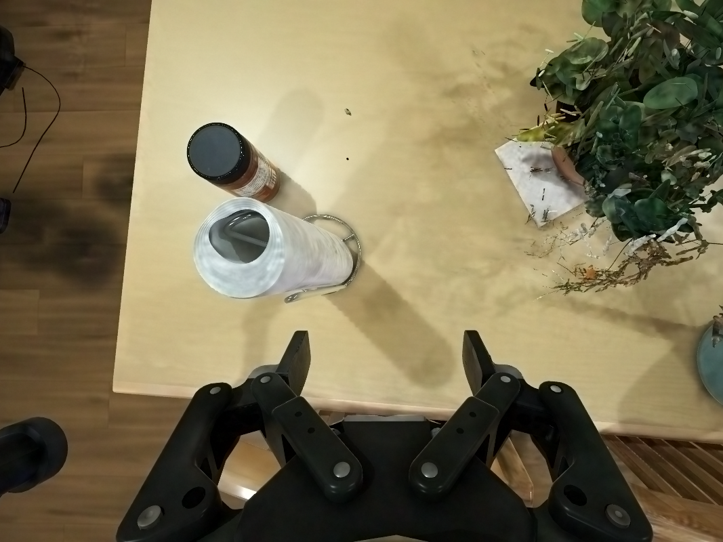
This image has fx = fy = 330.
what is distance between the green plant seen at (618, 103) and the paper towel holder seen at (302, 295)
0.346 meters

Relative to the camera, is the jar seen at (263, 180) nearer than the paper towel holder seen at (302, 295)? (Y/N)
N

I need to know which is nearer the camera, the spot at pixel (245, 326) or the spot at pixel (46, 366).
The spot at pixel (245, 326)

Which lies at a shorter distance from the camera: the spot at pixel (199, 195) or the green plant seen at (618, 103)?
The green plant seen at (618, 103)

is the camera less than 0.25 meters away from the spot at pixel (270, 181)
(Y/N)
N

